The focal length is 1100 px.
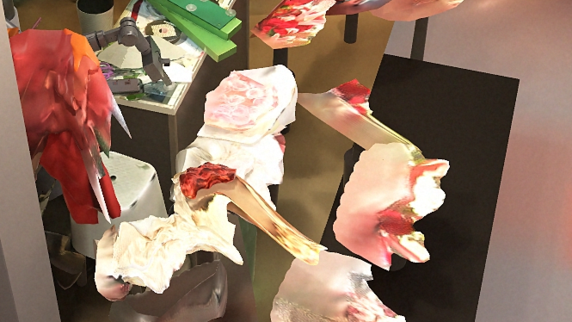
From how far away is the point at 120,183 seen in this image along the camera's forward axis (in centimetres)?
410.3

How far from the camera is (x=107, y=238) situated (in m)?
3.601

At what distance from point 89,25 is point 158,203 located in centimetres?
128.7

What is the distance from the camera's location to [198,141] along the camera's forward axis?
4.228 m

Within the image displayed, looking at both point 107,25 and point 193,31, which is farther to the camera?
point 107,25

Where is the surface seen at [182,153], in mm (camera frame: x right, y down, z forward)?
(-388, -27, 4135)

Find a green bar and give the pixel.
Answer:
(228, 32)

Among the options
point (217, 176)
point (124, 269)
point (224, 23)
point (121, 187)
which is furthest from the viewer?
point (224, 23)

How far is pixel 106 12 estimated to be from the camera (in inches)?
200.53

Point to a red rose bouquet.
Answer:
(215, 184)

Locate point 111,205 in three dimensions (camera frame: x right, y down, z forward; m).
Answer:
(-0.608, 0.154, 3.832)

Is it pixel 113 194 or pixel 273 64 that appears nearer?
pixel 113 194

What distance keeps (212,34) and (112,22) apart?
0.972 meters

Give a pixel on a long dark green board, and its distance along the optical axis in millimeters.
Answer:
(213,15), 4397 millimeters

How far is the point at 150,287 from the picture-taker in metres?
3.397

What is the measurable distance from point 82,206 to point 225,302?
610mm

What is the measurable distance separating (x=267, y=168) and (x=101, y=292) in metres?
0.944

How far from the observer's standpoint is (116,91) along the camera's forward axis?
417.0cm

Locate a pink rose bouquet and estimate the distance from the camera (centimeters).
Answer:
(267,92), 437.3 centimeters

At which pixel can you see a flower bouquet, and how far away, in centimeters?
(291, 21), 468.1 centimeters

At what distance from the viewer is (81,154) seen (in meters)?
3.657

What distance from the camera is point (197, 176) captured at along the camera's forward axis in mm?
3720
